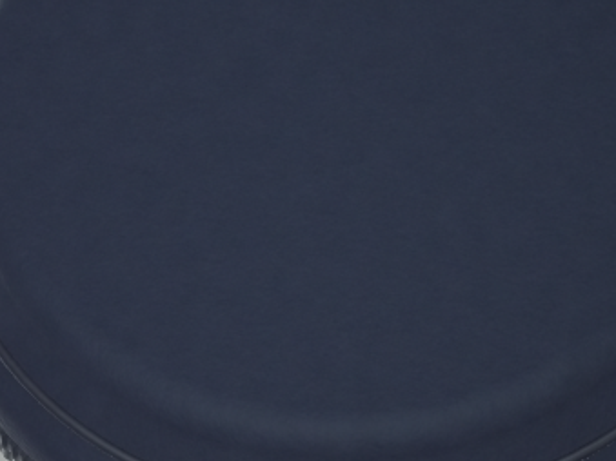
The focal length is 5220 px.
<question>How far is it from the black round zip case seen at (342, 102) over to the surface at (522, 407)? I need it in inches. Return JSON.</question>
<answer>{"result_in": 1.6}</answer>
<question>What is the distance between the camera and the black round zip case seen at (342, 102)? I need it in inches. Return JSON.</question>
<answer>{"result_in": 21.9}</answer>
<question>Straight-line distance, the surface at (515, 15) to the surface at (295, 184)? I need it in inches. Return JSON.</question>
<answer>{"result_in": 1.2}</answer>
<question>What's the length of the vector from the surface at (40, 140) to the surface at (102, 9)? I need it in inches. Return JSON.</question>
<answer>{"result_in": 0.7}</answer>
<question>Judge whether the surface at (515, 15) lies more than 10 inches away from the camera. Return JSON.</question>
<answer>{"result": true}</answer>
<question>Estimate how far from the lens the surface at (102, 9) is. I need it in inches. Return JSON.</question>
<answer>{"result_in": 22.3}</answer>
